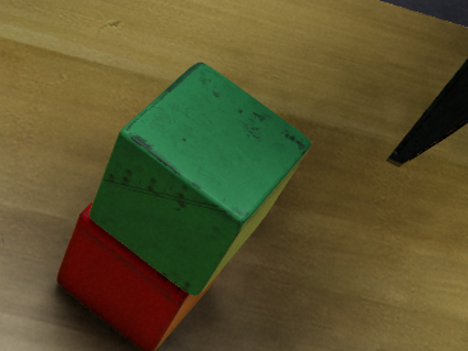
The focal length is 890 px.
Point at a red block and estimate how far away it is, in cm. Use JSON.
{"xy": [138, 295], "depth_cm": 26.7}
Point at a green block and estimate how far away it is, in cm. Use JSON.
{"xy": [235, 161], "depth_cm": 23.3}
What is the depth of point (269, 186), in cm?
23.2
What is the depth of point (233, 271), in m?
0.316
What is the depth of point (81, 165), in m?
0.322
